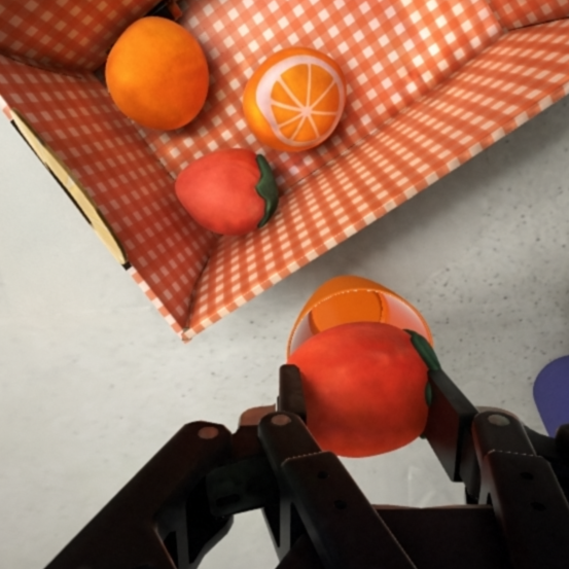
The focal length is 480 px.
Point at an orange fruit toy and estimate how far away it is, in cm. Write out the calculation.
Location: (301, 119)
Edge pixels: (250, 77), (338, 121)
Span in pixels = √((338 − 250)² + (121 − 77)²) = 98 px
Actual span ≈ 5.4 cm
Distance from the camera = focal length × actual span / span in pixels = 480 × 5.4 / 98 = 26.4 cm
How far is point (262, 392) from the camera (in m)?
0.357
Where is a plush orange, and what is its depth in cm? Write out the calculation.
Location: (141, 84)
Edge pixels: (130, 118), (188, 31)
Span in pixels = √((188 − 130)² + (118 − 31)²) = 105 px
Actual span ≈ 5.6 cm
Distance from the camera = focal length × actual span / span in pixels = 480 × 5.6 / 105 = 25.6 cm
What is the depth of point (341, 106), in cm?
26.4
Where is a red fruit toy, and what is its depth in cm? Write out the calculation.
Location: (353, 414)
Edge pixels: (350, 323), (391, 451)
Span in pixels = √((391 − 350)² + (451 − 323)²) = 134 px
Actual span ≈ 4.5 cm
Distance from the camera = focal length × actual span / span in pixels = 480 × 4.5 / 134 = 16.1 cm
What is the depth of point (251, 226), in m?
0.278
